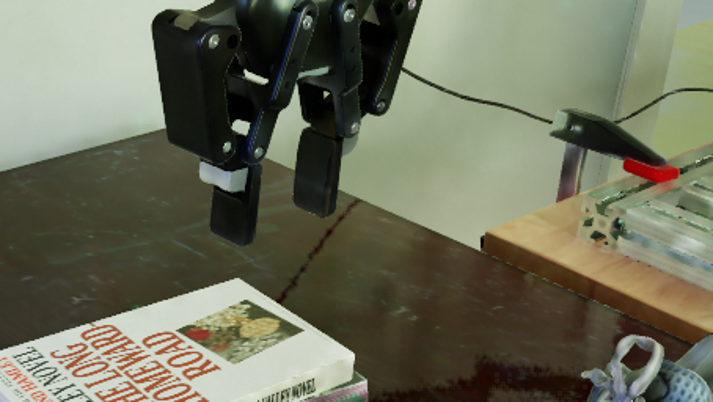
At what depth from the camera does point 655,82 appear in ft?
6.17

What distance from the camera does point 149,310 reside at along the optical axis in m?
0.71

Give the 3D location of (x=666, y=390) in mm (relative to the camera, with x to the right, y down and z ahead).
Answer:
(132, 81, 551)

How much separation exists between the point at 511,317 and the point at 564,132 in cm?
28.0

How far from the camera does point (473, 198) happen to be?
5.346 feet

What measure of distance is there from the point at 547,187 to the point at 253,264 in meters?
0.95

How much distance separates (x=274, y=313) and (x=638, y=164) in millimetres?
426

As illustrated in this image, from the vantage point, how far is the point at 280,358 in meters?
0.68

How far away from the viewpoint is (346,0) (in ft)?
1.70

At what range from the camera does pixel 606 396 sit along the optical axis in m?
0.57

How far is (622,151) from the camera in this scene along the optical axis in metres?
1.05

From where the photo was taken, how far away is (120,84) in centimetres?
110.4

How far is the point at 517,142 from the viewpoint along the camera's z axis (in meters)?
1.67

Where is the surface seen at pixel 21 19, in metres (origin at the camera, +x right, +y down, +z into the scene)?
(-0.270, -0.146, 1.000)

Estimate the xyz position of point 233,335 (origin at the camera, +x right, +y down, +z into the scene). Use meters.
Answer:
(-0.068, 0.074, 0.695)
